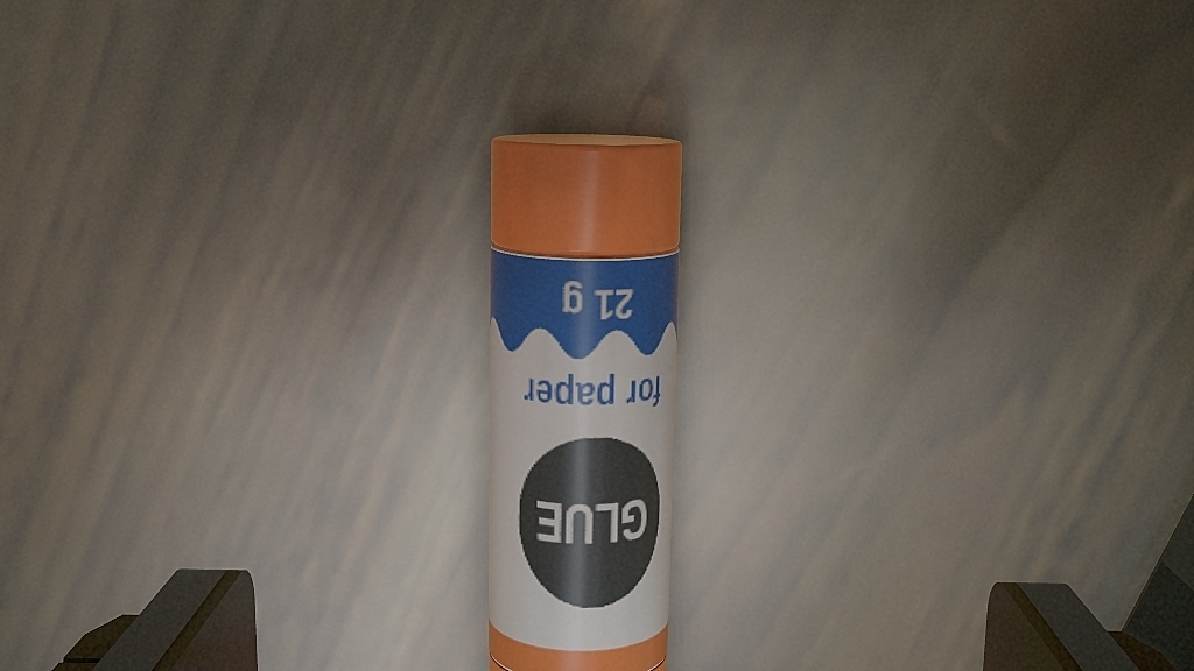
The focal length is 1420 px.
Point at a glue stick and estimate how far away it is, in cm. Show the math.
Location: (602, 609)
Endpoints: (489, 401), (675, 403)
Size in pixels = √((675 − 489)² + (403 − 401)²) = 186 px
Real size ≈ 2.7 cm
Distance from the camera = focal length × real size ÷ size in pixels = 1420 × 2.7 ÷ 186 = 20.6 cm
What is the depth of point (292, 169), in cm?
22.2
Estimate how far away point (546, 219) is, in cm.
19.7
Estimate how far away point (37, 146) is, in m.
0.222
